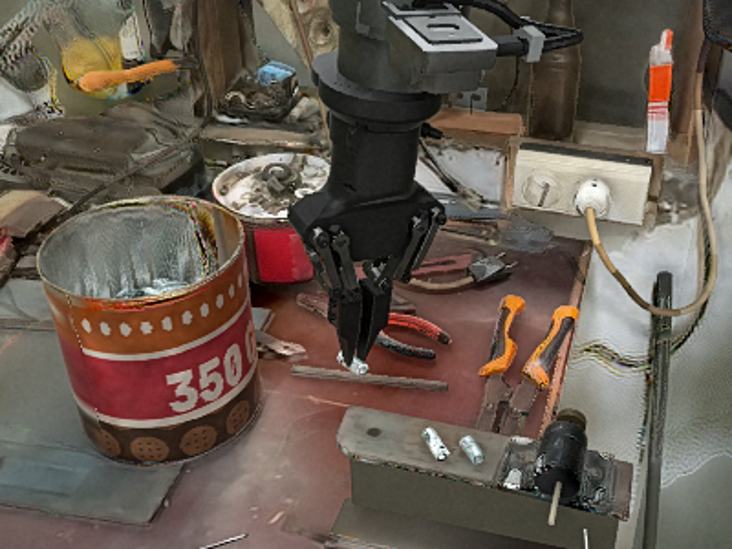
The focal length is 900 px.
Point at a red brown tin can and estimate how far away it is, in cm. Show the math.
Position in the image: (158, 414)
Endpoints: (133, 197), (166, 464)
Apparent size = sqrt((166 - 133)**2 + (464 - 197)**2) = 269 px
True size ~ 21.6 cm
Distance from the camera = focal length * true size / apparent size = 900 * 21.6 / 269 = 72.3 cm
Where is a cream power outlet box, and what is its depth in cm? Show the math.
Position in the image: (548, 171)
Endpoints: (509, 170), (658, 191)
Apparent size = sqrt((658 - 509)**2 + (191 - 170)**2) = 150 px
True size ~ 15.9 cm
Distance from the camera = focal length * true size / apparent size = 900 * 15.9 / 150 = 95.4 cm
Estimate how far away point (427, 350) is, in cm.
81.8
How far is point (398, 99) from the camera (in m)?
0.470
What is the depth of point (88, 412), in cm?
68.9
